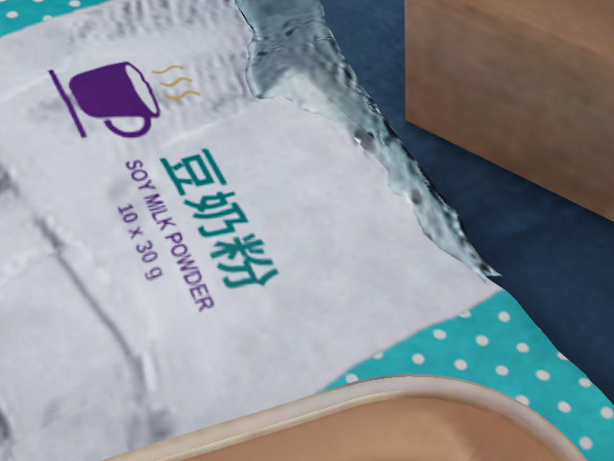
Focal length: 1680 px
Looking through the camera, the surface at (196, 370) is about 35.6 centimeters away.
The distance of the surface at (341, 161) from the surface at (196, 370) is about 6.8 centimeters.
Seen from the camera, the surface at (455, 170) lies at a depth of 43.0 centimeters.
